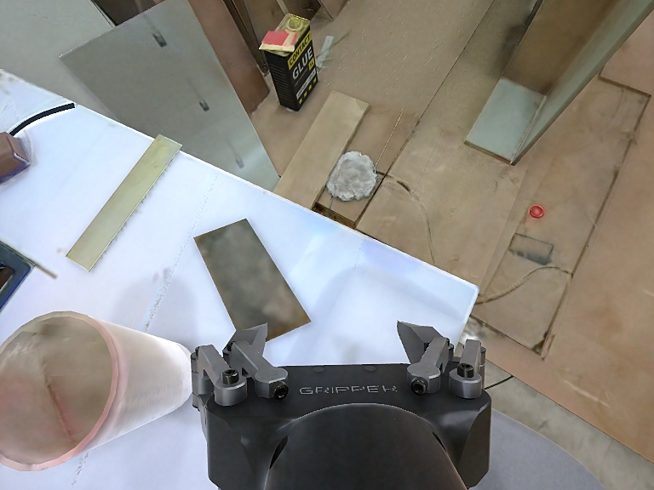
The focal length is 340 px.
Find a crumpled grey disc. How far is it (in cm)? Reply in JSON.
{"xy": [360, 172], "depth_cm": 112.8}
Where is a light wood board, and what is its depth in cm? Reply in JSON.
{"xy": [338, 124], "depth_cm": 121.8}
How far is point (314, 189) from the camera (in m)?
1.15
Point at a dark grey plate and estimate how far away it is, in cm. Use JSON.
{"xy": [248, 307], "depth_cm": 29.5}
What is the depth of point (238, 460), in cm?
9.8
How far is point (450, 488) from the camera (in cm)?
6.5
